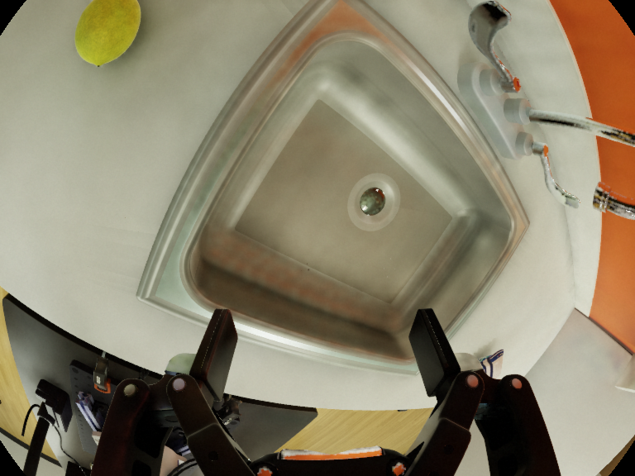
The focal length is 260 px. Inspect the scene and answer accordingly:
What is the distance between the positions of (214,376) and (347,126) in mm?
323

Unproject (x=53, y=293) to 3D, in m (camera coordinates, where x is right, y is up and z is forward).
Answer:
(-0.303, -0.064, 0.181)

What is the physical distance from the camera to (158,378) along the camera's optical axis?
292mm

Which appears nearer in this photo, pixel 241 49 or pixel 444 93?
pixel 241 49

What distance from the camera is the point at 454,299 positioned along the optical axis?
414mm

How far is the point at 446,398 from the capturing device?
6.6cm

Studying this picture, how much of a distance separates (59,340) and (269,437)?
432 millimetres

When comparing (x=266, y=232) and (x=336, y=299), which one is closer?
(x=266, y=232)

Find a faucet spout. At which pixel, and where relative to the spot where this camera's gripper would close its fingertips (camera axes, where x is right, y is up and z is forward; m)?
[534,114], offset (0.232, 0.168, 0.063)

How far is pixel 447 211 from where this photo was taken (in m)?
0.431

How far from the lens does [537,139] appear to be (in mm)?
294

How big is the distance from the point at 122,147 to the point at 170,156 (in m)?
0.047

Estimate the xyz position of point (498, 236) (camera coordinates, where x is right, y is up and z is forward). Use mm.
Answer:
(322, 2, 384)

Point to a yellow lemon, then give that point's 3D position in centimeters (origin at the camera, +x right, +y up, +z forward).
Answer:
(118,25), at (-13.5, 14.4, 9.5)

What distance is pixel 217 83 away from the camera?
17.0cm

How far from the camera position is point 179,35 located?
0.142 m

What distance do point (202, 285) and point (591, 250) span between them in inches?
33.90

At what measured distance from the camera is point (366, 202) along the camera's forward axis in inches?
15.18

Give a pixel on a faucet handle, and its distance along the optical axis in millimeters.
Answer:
(484, 16), 115 millimeters

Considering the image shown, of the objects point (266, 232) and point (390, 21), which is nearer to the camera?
point (390, 21)
